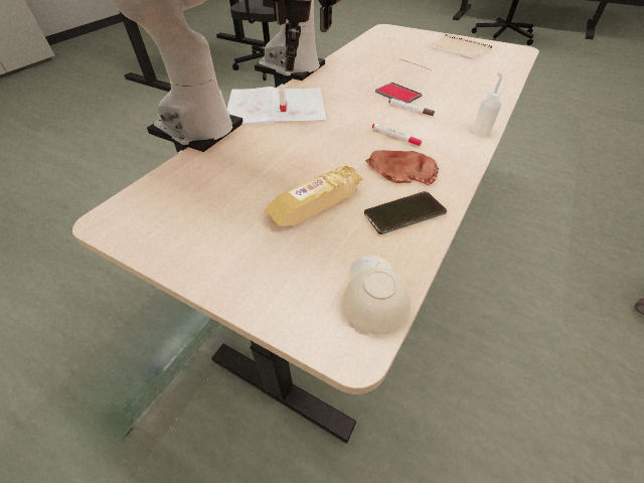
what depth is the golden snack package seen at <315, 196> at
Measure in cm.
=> 70.1 cm.
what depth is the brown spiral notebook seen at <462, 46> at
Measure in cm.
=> 137.9 cm.
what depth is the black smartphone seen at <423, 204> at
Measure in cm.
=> 73.9 cm.
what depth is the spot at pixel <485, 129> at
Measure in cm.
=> 92.5 cm.
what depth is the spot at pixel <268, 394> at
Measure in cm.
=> 118.3 cm.
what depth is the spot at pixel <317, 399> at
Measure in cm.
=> 115.6 cm.
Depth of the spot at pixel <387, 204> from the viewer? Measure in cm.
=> 74.0 cm.
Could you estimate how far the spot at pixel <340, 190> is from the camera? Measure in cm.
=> 73.4 cm.
